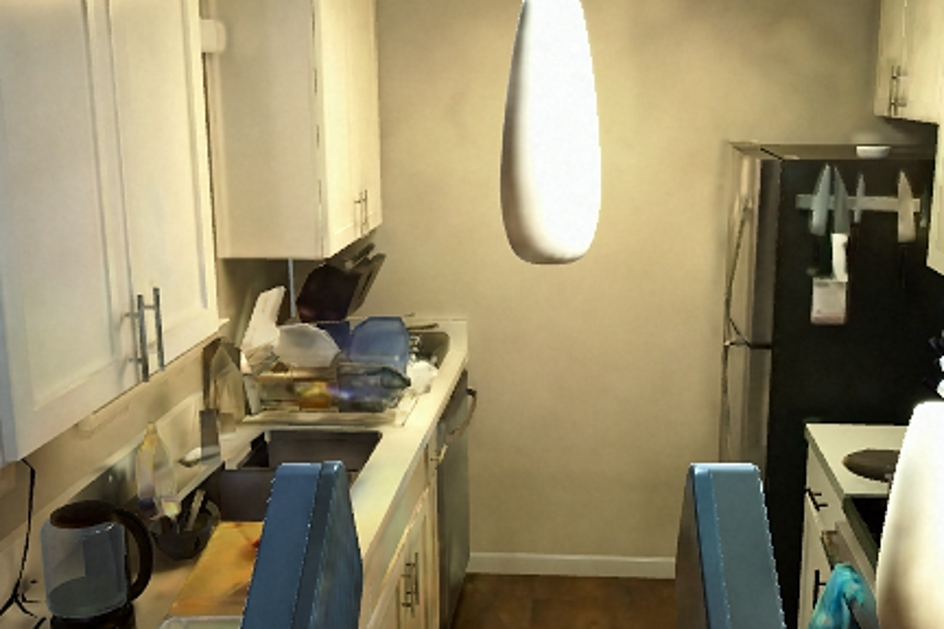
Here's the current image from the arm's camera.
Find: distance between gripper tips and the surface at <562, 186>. Roughly 6.4 cm.
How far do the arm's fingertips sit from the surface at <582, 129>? Roughly 7.1 cm.
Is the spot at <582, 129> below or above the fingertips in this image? Above.
